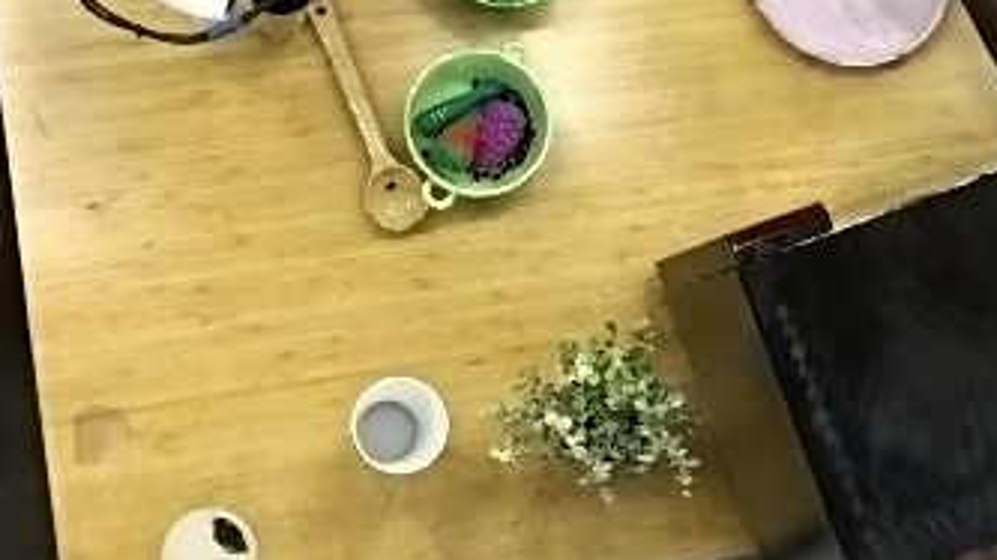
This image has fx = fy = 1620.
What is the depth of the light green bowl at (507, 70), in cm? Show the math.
Real size ≈ 15.7 cm
Edges: (456, 51), (499, 194)
Size in the image = √((499 − 456)² + (194 − 51)²) = 149 px
Distance from the camera = focal length × real size ÷ size in the image = 1620 × 15.7 ÷ 149 = 170.7 cm
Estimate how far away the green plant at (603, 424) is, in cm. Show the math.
Real size ≈ 18.8 cm
Edges: (491, 454), (682, 403)
Size in the image = √((682 − 491)² + (454 − 403)²) = 198 px
Distance from the camera = focal length × real size ÷ size in the image = 1620 × 18.8 ÷ 198 = 153.8 cm
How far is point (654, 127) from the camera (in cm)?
177.1
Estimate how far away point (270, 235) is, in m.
1.677
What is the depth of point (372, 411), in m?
1.661
